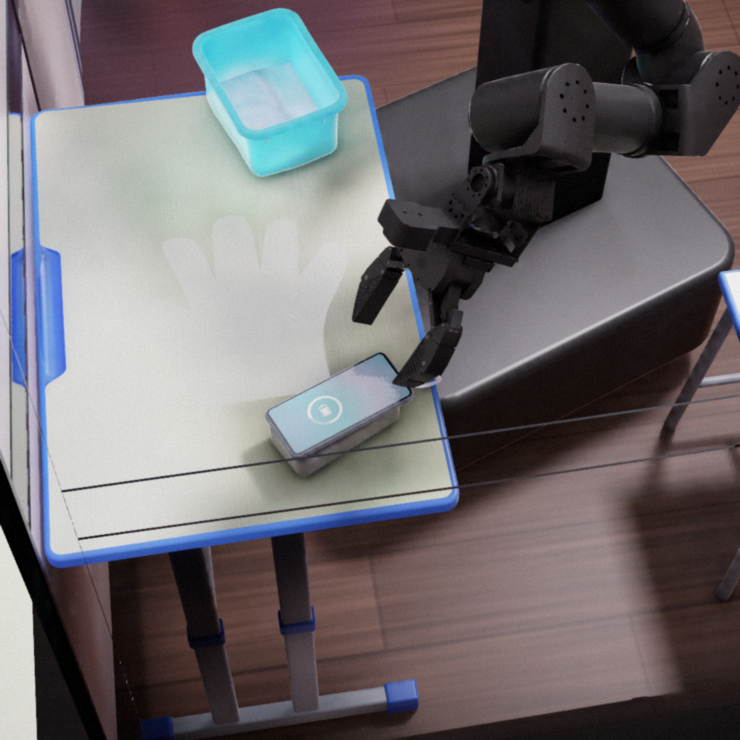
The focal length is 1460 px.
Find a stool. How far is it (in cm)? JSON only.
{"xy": [730, 285], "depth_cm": 214.7}
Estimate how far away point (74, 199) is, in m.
1.871
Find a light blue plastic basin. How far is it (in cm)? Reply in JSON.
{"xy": [249, 42], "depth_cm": 192.1}
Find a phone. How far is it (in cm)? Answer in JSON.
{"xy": [317, 420], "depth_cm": 163.6}
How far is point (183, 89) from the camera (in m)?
2.945
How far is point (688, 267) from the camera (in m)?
2.313
